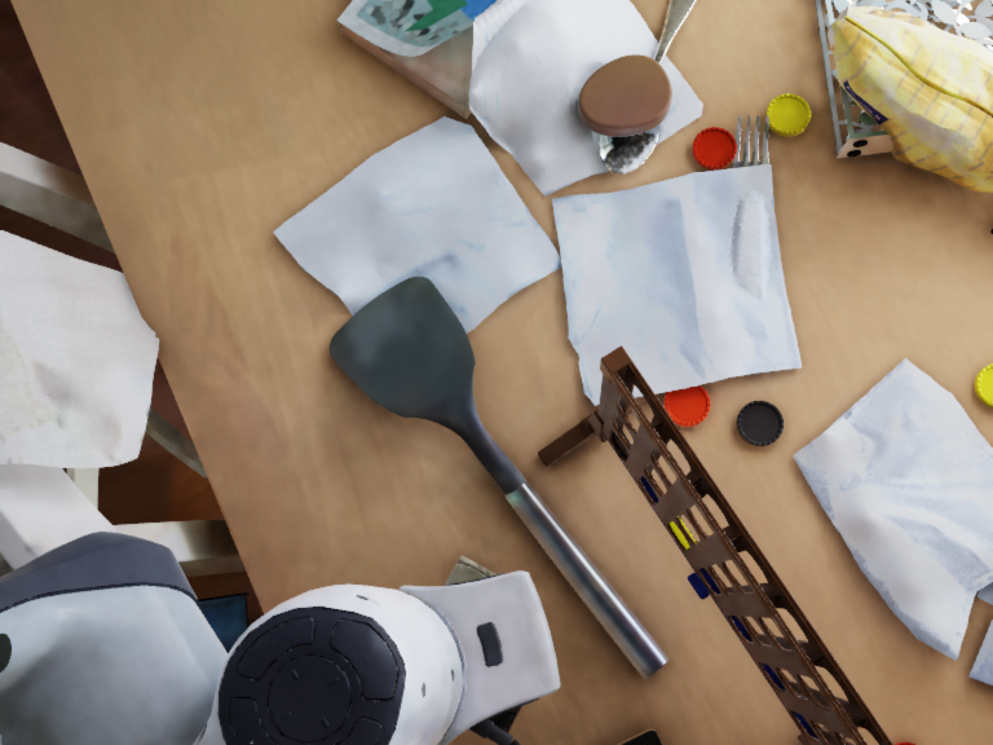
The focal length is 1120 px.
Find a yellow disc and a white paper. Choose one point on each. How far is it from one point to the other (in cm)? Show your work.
Yellow disc: pixel (786, 107), depth ~ 84.9 cm
White paper: pixel (431, 220), depth ~ 84.0 cm
Gap across the image ~ 28.3 cm
Depth gap = 84.9 - 84.0 = 0.9 cm
Straight-line distance = sqrt(gap across the image**2 + depth gap**2) = sqrt(28.3**2 + 0.9**2) = 28.3 cm
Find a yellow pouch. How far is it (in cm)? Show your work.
Position in the image: (954, 82)
Edge pixels: (892, 155), (942, 31)
Span in the image = sqrt((942 - 892)**2 + (155 - 31)**2) = 134 px
True span ~ 9.3 cm
Depth = focal length * true span / span in the image = 1120 * 9.3 / 134 = 77.7 cm
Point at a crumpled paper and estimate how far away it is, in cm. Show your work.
Position in the image: (931, 490)
Edge pixels: (850, 408), (986, 585)
Span in the image = sqrt((986 - 850)**2 + (585 - 408)**2) = 223 px
True span ~ 14.8 cm
Depth = focal length * true span / span in the image = 1120 * 14.8 / 223 = 74.3 cm
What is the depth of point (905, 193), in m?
0.835
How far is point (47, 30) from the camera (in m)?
0.906
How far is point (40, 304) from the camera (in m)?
0.755
